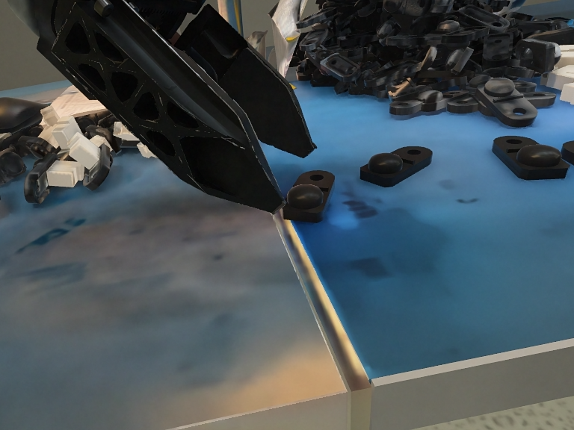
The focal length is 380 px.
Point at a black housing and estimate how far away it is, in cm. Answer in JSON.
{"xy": [298, 204], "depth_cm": 16.8}
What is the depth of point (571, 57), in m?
0.27
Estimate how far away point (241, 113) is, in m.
0.11
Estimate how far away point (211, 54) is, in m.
0.17
